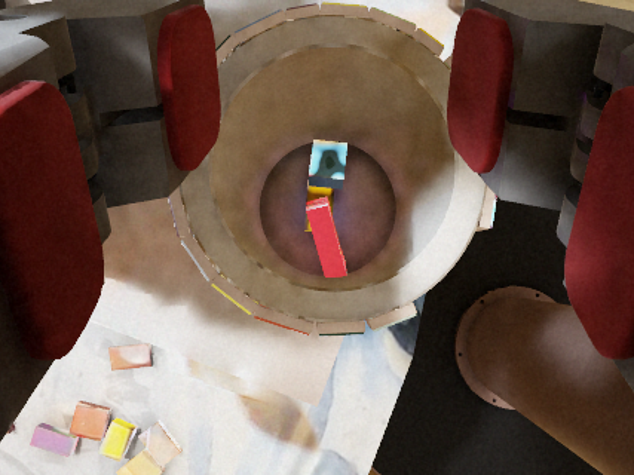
Prompt: How far is the surface at [52, 181] located from the terracotta tile near [135, 358]? I need it in inches. Leave out the unit.
Response: 10.4

Prompt: What depth would a depth sensor at the camera report for the surface at [112, 112]? I need it in inches. Leave out the unit.
Response: 4.1

Prompt: The surface at [287, 392] vs the surface at [364, 91]: how much deeper into the scene is the first? I need it in inches. Leave out the unit.
Response: 3.9

Prompt: what is distance of the surface at [584, 352] to the camera
I need it in inches. Leave out the unit.
Response: 20.1

Prompt: What's the distance from my viewpoint to the surface at [576, 88]? I need it in inches. Leave out the unit.
Response: 3.8

Prompt: What is the depth value of the terracotta tile near [135, 358]? I need it in inches. Leave out the unit.
Response: 12.2

